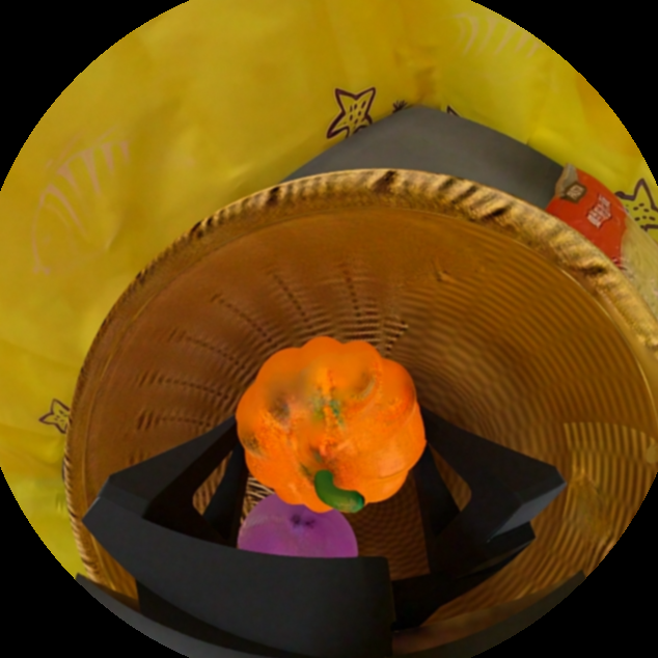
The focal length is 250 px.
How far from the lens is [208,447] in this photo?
0.066m

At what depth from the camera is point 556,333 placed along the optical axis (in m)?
0.063

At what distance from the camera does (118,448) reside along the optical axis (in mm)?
84

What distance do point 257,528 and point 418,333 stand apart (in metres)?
0.142

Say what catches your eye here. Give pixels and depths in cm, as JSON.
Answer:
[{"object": "orange pumpkin", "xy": [365, 417], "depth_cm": 7.6}]

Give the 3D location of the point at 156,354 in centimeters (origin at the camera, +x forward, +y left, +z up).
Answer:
(10.0, 8.5, -1.2)

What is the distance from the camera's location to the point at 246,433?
0.083m

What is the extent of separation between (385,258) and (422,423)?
0.070 meters

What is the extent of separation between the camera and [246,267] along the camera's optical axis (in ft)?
0.311

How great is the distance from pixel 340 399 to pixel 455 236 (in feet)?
0.201

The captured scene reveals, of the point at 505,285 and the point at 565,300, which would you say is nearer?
the point at 565,300

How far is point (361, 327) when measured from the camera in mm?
150

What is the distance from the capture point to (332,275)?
118 mm

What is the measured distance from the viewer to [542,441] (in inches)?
3.42

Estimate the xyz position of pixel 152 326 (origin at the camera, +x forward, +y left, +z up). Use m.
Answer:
(0.085, 0.074, 0.001)

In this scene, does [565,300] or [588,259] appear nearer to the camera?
[588,259]

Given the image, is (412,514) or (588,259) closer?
(588,259)

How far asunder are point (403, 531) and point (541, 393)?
12.1 cm
